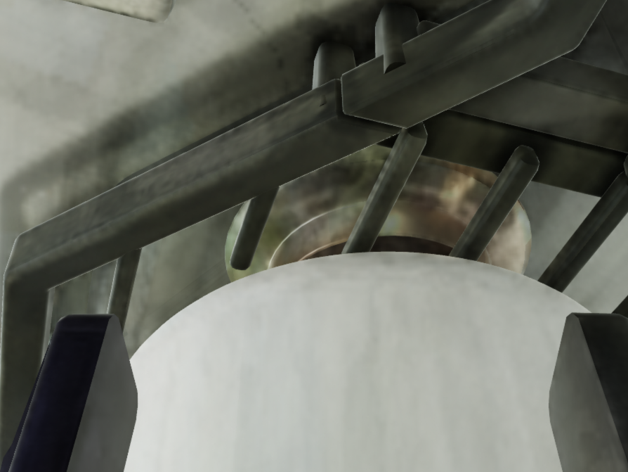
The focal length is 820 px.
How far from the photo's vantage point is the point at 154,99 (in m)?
0.268

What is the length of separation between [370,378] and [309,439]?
0.022m

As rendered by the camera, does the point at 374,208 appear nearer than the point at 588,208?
Yes

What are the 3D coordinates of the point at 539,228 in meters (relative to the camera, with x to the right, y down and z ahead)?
(0.095, -0.003, 0.342)

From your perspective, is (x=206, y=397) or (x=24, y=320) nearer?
(x=206, y=397)

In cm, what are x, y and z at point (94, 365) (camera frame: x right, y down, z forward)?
(-2.6, 1.5, 9.7)

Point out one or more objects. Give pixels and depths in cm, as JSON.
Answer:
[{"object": "stove grate", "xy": [98, 242], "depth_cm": 25.7}]

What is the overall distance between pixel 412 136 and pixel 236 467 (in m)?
0.100

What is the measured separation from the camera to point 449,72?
0.212 metres

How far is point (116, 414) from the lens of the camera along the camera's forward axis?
0.349 ft

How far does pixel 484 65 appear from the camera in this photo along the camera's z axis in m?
0.211

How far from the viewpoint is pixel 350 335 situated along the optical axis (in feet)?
0.702

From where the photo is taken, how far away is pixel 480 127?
242 millimetres

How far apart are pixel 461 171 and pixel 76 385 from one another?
0.234 metres

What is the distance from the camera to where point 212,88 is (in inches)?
10.42

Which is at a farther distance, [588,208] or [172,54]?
[588,208]

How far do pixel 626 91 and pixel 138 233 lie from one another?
0.503ft

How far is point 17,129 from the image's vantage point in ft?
0.907
